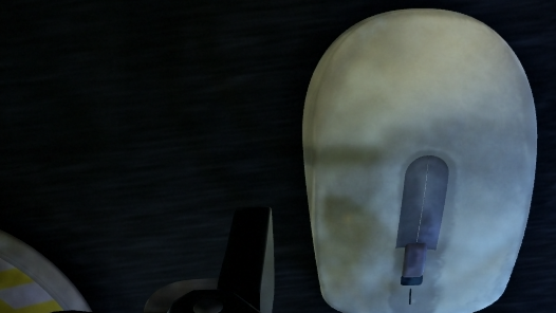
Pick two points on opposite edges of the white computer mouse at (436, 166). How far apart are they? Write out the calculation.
True size ≈ 5.9 cm
Edge pixels: (304, 166), (535, 166)
Size in pixels = 535 − 304 = 231 px
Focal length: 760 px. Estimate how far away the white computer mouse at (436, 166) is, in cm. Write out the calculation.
Depth = focal length × true size ÷ size in pixels = 760 × 5.9 ÷ 231 = 19.4 cm
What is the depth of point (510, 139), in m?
0.19
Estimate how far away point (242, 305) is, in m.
0.11
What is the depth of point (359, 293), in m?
0.21
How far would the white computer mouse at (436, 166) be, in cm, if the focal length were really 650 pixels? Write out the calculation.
Depth = focal length × true size ÷ size in pixels = 650 × 5.9 ÷ 231 = 16.6 cm
